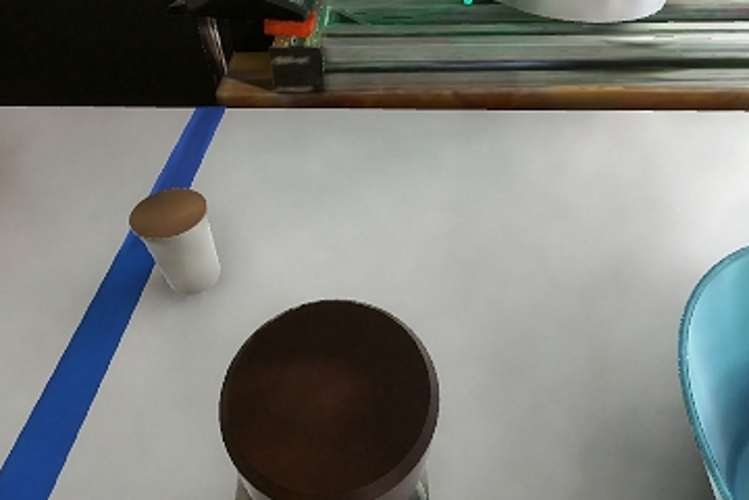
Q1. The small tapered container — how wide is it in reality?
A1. Probably around 3.0 cm.

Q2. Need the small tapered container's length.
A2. That's around 5.4 cm.

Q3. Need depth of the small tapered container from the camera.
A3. It's about 21.1 cm away.

